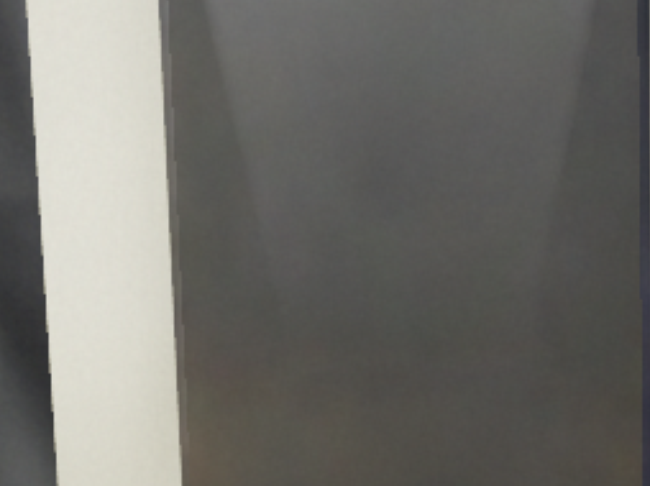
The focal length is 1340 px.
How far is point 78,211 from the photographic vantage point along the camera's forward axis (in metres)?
0.120

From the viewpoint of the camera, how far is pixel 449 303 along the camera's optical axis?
82 mm

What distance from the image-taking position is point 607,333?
8.0cm

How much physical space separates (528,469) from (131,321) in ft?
0.160

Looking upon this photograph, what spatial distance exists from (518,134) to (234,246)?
0.061 ft

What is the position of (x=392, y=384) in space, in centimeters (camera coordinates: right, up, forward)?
(0.4, -0.9, 8.3)

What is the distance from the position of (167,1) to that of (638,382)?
0.037 metres

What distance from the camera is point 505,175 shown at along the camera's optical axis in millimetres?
80

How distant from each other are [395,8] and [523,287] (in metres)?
0.018

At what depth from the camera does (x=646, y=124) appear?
0.260ft

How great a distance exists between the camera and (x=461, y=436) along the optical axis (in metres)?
0.082

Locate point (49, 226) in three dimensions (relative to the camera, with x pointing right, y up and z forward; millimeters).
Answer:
(-24, 1, 120)

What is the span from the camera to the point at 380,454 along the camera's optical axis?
0.083 m

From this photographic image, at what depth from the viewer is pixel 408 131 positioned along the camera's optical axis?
0.081 m

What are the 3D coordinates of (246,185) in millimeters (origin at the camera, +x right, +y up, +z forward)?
(-5, 4, 83)

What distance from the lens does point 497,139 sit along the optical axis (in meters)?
0.080

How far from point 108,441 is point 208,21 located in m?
0.052
